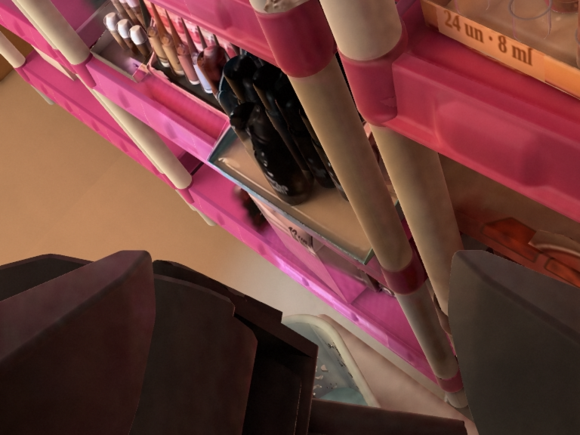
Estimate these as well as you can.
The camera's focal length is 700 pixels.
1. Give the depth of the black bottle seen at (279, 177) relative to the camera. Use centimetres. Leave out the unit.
64.5
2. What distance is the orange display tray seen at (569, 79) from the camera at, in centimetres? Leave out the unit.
27.6
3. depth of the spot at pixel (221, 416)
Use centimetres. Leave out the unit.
17.2
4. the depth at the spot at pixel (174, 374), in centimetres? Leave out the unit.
16.6
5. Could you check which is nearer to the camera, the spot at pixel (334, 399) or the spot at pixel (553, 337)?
spot at pixel (553, 337)
